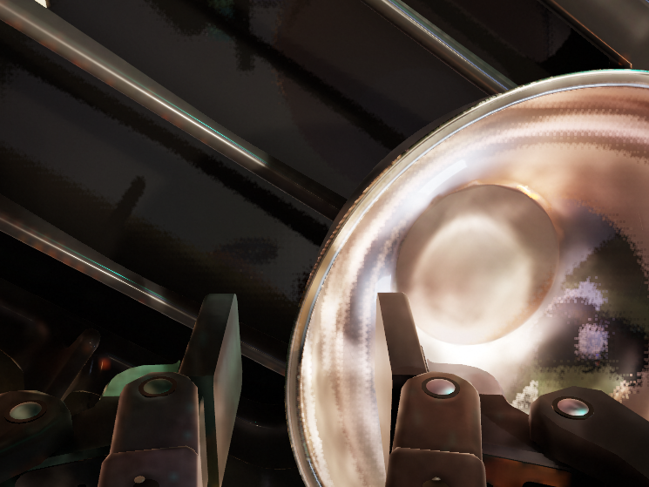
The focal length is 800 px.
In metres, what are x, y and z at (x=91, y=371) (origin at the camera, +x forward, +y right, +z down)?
(0.265, -0.078, 0.043)

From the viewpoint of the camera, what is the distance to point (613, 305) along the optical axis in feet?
0.732

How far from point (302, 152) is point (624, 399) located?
122 millimetres

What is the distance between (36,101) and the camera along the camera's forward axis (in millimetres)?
246

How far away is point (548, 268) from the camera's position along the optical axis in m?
0.226

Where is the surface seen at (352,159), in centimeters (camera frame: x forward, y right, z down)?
(26.3, 0.9, -2.8)

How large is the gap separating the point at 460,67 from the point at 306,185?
0.049 metres

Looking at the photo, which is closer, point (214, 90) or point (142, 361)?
point (214, 90)

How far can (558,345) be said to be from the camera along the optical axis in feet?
0.752

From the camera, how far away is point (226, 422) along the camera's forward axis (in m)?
0.146

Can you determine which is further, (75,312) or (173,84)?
(75,312)

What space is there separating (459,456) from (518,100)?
0.074m

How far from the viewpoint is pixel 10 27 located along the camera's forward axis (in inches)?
9.22

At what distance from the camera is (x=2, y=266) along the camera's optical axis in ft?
0.899

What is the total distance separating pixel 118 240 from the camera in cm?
27.2

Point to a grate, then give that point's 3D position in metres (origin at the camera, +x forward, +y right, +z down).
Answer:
(46, 30), at (0.182, -0.063, -0.049)

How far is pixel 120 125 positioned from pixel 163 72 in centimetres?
2.3

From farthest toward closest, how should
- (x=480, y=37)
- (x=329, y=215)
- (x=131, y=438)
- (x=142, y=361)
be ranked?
(x=142, y=361), (x=480, y=37), (x=329, y=215), (x=131, y=438)
